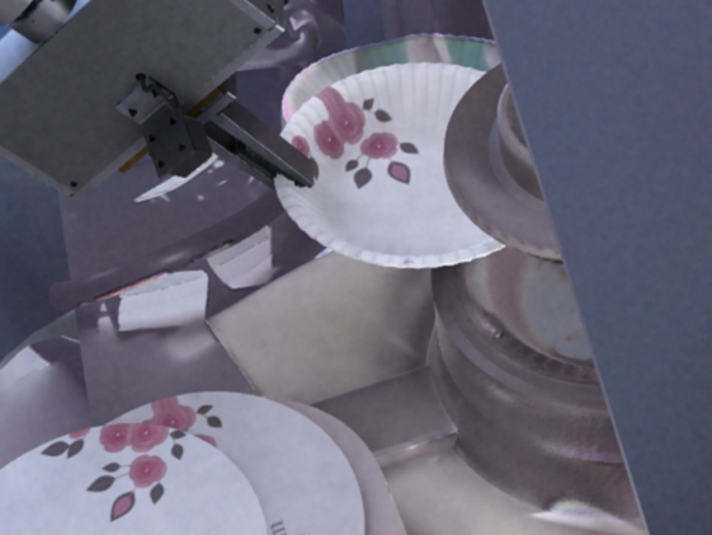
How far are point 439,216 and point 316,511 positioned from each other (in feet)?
0.62

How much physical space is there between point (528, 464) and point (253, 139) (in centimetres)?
23.1

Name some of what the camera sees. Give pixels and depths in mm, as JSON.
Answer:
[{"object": "white paper disc", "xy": [296, 463], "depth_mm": 833}, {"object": "hose", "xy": [93, 290], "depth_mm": 1007}]

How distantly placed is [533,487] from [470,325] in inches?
3.79

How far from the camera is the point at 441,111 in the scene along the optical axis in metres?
0.94

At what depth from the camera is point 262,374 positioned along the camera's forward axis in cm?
95.4

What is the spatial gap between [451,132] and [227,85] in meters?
0.12

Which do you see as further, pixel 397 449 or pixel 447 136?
pixel 397 449

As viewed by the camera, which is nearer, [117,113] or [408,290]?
[117,113]

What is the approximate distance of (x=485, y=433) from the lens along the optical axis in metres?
0.86

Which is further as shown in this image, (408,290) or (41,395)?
(41,395)

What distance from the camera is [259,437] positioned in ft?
2.78

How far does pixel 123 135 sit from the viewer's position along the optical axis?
830 mm

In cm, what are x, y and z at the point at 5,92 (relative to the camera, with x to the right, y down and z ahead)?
(-18.0, -9.0, 80.2)

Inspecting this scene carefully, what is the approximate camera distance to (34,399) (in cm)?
114.0

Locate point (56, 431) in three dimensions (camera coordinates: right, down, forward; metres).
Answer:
(-0.223, 0.122, 1.159)

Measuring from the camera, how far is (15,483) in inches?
33.91

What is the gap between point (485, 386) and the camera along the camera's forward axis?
83.5cm
